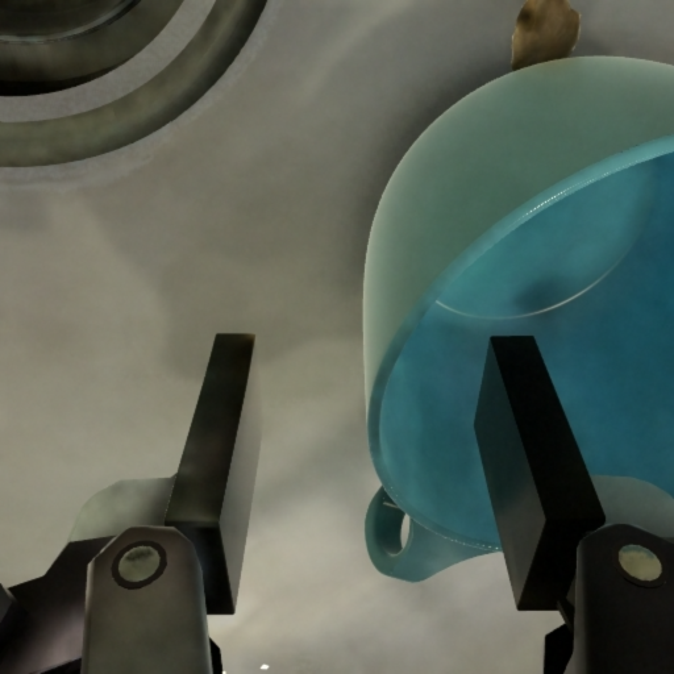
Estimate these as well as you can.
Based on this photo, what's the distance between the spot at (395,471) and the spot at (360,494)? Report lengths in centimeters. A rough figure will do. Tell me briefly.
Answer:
Approximately 11 centimetres.
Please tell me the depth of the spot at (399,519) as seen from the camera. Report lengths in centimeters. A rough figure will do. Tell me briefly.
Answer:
16 centimetres or so.
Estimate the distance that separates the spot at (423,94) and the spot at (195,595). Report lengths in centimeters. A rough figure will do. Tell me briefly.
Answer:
~11 centimetres
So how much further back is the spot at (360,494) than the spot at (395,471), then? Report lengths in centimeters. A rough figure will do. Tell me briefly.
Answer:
Close to 11 centimetres.
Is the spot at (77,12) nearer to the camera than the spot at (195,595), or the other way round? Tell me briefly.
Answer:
The spot at (195,595) is in front.
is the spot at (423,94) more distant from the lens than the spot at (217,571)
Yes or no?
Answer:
yes
